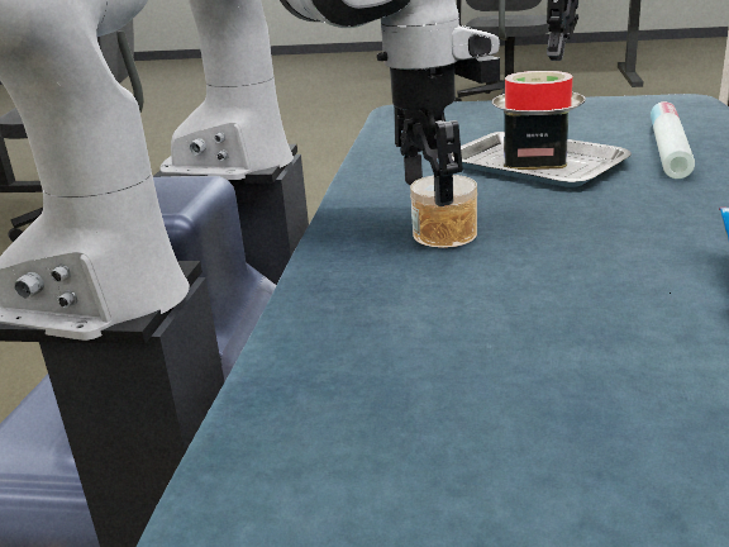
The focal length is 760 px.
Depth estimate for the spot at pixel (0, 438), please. 49.2 inches
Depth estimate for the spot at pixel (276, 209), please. 49.7 inches
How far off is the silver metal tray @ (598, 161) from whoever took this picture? 47.1 inches
